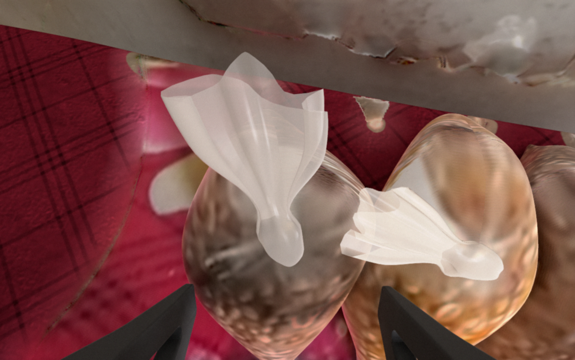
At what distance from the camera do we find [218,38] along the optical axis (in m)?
0.462

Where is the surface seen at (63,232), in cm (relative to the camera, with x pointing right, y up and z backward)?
(-14.0, -3.3, -18.1)

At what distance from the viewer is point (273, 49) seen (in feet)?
1.431

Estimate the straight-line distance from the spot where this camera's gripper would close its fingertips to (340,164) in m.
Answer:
0.059

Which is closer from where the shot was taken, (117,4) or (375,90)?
(375,90)

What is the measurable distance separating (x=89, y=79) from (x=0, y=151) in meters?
0.077

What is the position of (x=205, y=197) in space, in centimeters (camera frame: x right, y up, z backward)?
(-3.2, -0.7, -11.1)

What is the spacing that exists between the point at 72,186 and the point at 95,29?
1.776ft

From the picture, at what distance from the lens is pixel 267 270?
0.315ft

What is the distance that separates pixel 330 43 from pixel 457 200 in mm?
340

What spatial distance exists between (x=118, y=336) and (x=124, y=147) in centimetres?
16.0

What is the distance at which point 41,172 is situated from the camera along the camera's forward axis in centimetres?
19.4

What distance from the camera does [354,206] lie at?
0.354ft

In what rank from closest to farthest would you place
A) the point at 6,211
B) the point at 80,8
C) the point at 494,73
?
the point at 6,211 → the point at 494,73 → the point at 80,8

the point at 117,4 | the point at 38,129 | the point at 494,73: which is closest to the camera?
the point at 38,129

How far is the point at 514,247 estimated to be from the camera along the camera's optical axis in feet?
0.329

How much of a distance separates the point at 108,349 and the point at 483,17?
38.1 cm

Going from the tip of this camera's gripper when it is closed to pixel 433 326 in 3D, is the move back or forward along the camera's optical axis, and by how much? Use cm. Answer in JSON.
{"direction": "back", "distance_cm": 3.4}

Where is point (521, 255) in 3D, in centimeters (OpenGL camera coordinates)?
(8.2, -2.7, -10.2)

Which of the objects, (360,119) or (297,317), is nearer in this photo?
(297,317)

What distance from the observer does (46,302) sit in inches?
6.58

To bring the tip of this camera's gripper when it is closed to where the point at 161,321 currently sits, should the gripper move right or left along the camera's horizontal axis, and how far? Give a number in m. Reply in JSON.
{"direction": "left", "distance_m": 0.036}

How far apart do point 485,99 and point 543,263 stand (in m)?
0.322

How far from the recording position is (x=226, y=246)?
0.100m

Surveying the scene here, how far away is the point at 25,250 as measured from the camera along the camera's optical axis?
0.579 ft

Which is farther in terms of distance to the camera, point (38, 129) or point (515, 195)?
point (38, 129)

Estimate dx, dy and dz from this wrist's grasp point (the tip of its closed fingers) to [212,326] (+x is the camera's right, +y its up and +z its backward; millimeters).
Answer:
(-42, -38, -55)
